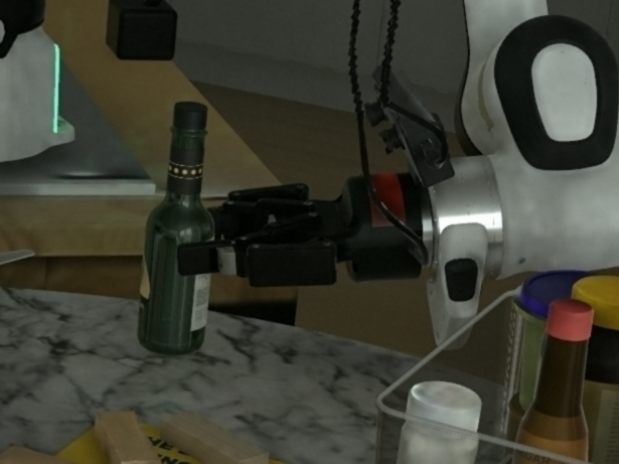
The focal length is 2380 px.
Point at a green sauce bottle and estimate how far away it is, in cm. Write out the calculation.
Position in the image: (177, 216)
Opposite edges: (168, 356), (188, 129)
Apparent size = sqrt((188 - 168)^2 + (356 - 129)^2) = 228 px
Real size ≈ 16.0 cm
Distance = focal length * real size / apparent size = 2380 * 16.0 / 228 = 167.0 cm
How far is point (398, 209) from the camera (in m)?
1.628
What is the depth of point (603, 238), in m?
1.648
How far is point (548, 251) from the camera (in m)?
1.649
